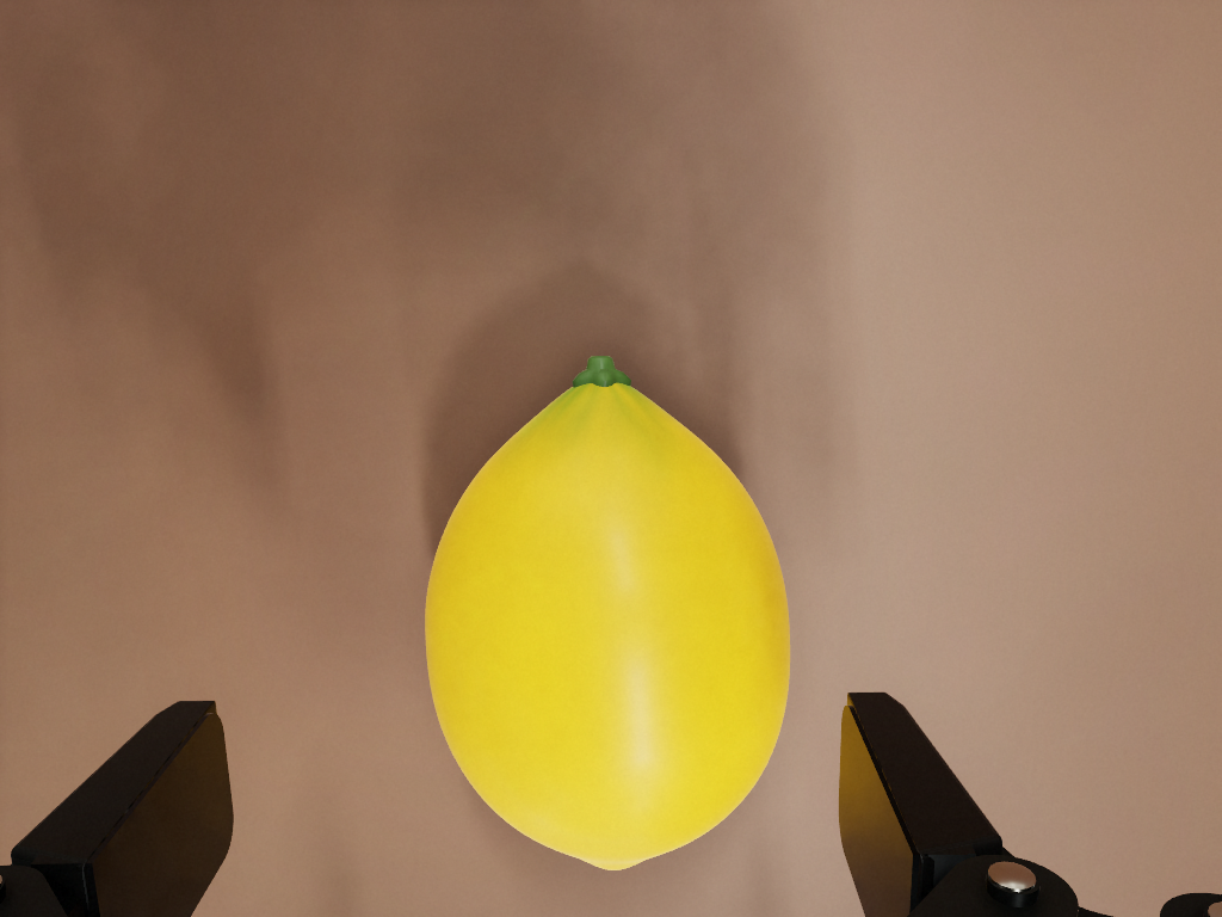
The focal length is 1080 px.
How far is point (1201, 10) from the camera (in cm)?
20.2
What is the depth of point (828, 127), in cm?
20.8
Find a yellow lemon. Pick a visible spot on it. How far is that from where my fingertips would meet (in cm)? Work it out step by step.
Where the fingertips would meet: at (540, 721), depth ≈ 16.6 cm
Yellow lemon: at (593, 651), depth ≈ 16.8 cm
Forward = object depth - fingertip depth = 16.8 - 16.6 = 0.2 cm
Right of the fingertips ≈ 0.8 cm
Down from the fingertips ≈ -1.1 cm
Total distance = √(forward² + right² + down²) = √(0.2² + 0.8² + (-1.1)²) = 1.4 cm
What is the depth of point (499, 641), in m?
0.173
